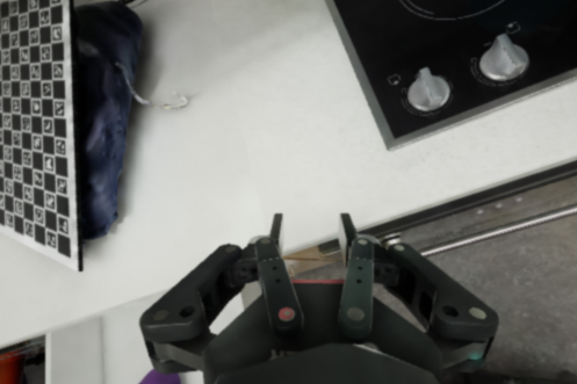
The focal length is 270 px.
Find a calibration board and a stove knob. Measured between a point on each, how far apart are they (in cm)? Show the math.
Calibration board: at (42, 195), depth ≈ 39.2 cm
Stove knob: at (431, 87), depth ≈ 27.5 cm
Difference in the image plane ≈ 52.2 cm
Depth difference = 39.2 − 27.5 = 11.7 cm
Total distance = √(difference in the image plane² + depth difference²) = √(52.2² + 11.7²) = 53.5 cm
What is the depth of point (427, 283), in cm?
12.1
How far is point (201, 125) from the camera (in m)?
0.391
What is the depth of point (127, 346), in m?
0.538
